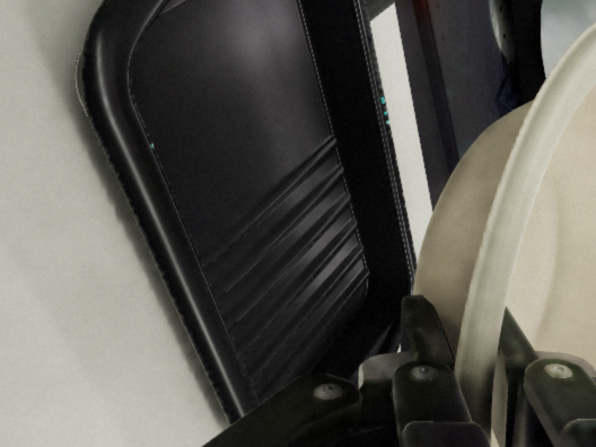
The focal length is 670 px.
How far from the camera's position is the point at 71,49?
227 millimetres

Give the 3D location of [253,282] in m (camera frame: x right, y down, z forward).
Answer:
(-0.021, 0.028, 0.316)

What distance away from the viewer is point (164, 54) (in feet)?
0.83

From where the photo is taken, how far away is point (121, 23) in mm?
203

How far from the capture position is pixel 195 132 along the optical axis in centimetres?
27.3

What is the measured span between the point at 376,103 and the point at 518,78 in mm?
349

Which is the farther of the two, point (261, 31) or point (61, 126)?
point (261, 31)

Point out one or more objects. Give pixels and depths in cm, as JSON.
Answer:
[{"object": "black ribbed baking tray", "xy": [238, 45], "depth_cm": 28.4}]

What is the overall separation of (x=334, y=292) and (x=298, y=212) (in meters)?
0.06

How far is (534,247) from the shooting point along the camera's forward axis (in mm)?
226

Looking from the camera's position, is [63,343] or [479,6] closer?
[63,343]

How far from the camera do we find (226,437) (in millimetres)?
107

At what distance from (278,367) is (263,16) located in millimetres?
170

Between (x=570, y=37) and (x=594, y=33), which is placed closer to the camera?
(x=594, y=33)

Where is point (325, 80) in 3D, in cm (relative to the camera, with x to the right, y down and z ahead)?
(1.4, -7.0, 33.0)

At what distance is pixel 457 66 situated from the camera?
1.692 ft

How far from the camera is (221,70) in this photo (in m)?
0.28

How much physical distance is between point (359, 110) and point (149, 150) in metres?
0.14
